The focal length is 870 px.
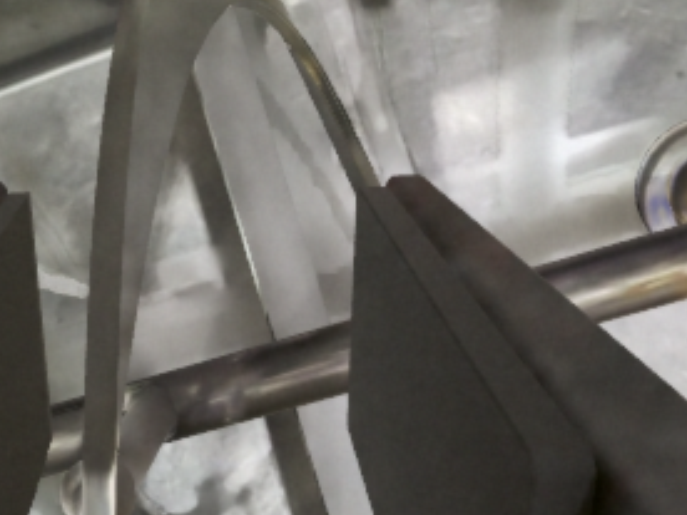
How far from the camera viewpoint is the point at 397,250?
71 millimetres

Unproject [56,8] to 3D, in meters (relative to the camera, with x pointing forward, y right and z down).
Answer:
(0.640, -0.216, -0.187)

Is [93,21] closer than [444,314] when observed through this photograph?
No

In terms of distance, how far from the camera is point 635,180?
722 mm

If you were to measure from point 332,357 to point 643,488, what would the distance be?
0.35 meters

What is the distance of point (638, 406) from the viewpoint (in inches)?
1.80

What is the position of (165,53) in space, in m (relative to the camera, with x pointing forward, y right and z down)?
(0.273, -0.056, -0.064)

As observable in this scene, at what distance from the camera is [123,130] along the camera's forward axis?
0.756ft

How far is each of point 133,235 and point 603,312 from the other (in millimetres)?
231

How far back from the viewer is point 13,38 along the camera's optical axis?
66.2cm

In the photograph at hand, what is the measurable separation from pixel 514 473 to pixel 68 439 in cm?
37.3

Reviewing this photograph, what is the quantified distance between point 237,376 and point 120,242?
0.18 meters

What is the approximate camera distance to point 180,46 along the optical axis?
0.947 ft

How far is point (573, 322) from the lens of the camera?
5.6 centimetres

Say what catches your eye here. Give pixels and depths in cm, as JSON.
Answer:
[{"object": "metal spiral mixer blade", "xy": [95, 454], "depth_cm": 21.2}, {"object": "grey metal strip", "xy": [280, 304], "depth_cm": 47.1}]

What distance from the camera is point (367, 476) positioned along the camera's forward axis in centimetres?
8.6
